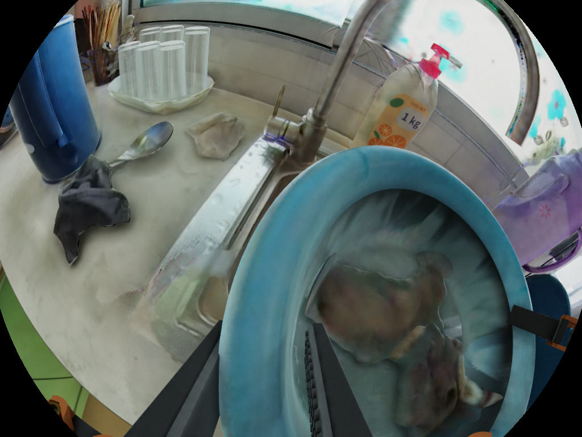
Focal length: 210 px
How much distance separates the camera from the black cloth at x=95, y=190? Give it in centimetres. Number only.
17
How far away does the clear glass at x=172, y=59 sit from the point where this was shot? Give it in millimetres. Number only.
255
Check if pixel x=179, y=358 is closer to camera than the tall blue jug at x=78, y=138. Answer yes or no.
yes
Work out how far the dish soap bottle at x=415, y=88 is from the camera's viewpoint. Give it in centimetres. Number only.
23
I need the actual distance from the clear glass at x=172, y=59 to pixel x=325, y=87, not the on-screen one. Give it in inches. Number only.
11
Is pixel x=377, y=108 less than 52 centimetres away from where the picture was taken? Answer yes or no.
yes
